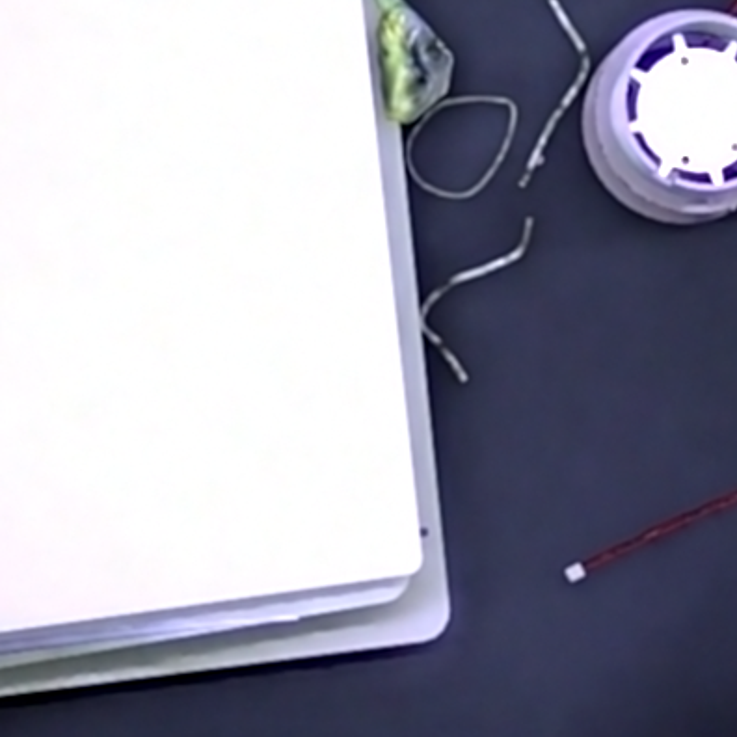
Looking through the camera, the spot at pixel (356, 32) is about 1.33 meters away.
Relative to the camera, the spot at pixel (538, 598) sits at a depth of 1.36 meters.
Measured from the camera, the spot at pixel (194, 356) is 1.31 meters away.
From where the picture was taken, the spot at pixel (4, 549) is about 1.30 meters away.
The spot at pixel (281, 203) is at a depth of 1.32 meters.
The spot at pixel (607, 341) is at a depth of 1.37 meters.
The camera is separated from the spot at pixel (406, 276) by 1.35 meters.
